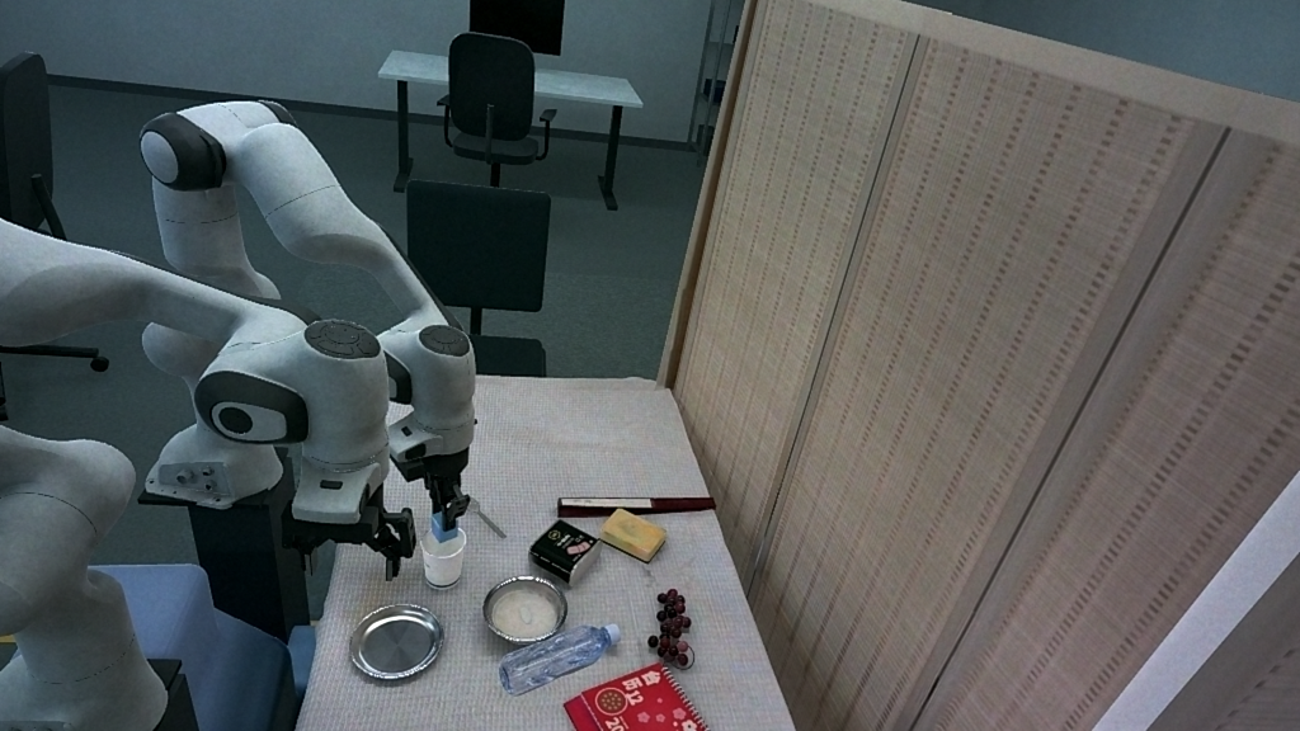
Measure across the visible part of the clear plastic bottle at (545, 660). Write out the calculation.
Physical size ≈ 17.9 cm
Edge pixels: (500, 680), (609, 634)
Apparent size = √((609 − 500)² + (680 − 634)²) = 118 px
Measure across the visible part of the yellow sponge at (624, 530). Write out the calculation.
Physical size ≈ 11.4 cm
Edge pixels: (605, 521), (659, 548)
Apparent size = √((659 − 605)² + (548 − 521)²) = 60 px
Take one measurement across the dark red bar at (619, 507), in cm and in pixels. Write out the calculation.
Physical size ≈ 32.7 cm
Edge pixels: (557, 507), (715, 507)
Apparent size = 715 − 557 = 158 px
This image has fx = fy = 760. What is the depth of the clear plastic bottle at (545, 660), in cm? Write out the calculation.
Distance from the camera = focal length × physical size ÷ apparent size = 760 × 17.9 ÷ 118 = 115.3 cm
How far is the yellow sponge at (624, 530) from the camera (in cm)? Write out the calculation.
Distance from the camera = focal length × physical size ÷ apparent size = 760 × 11.4 ÷ 60 = 144.4 cm
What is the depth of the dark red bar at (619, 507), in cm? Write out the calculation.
Distance from the camera = focal length × physical size ÷ apparent size = 760 × 32.7 ÷ 158 = 157.3 cm
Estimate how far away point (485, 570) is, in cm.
134.1
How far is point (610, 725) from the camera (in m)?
1.104
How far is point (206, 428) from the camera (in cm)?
132.7
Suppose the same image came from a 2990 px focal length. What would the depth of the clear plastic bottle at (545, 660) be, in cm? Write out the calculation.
Distance from the camera = focal length × physical size ÷ apparent size = 2990 × 17.9 ÷ 118 = 453.6 cm
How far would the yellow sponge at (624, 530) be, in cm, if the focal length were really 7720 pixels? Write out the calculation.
Distance from the camera = focal length × physical size ÷ apparent size = 7720 × 11.4 ÷ 60 = 1466.8 cm
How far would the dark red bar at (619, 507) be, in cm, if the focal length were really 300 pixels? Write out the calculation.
Distance from the camera = focal length × physical size ÷ apparent size = 300 × 32.7 ÷ 158 = 62.1 cm
